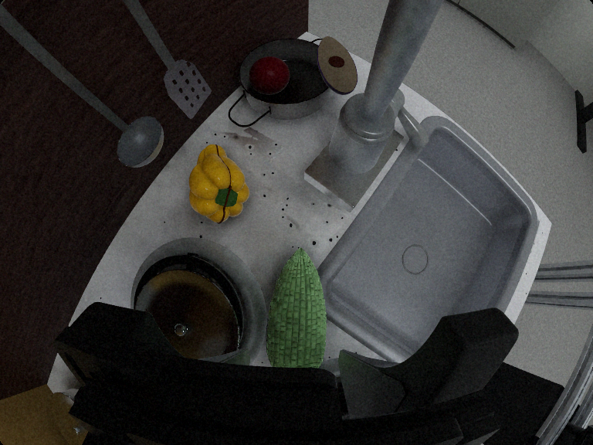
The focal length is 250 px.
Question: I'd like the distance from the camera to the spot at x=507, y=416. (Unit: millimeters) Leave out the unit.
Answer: 216

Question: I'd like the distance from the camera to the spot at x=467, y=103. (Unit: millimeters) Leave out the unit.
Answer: 786

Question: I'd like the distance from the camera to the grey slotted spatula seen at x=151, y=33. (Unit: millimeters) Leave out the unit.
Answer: 101

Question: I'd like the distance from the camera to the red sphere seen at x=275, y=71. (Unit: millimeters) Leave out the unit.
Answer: 191

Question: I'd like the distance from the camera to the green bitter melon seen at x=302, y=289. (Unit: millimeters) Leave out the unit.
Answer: 160

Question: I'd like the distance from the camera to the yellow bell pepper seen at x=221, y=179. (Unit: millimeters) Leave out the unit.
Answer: 165

